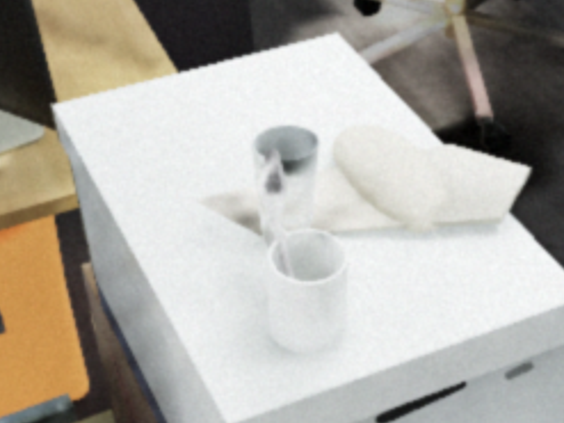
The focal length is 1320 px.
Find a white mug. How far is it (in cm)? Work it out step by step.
Position in the image: (297, 307)
Endpoints: (305, 229), (305, 353)
Apparent size = 353 - 229 = 124 px
Real size ≈ 10.2 cm
Distance from the camera = focal length * real size / apparent size = 1320 * 10.2 / 124 = 108.6 cm
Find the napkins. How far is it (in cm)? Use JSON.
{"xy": [412, 195], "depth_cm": 121.6}
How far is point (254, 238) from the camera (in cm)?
121.6
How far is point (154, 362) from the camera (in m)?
1.324
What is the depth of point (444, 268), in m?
1.173
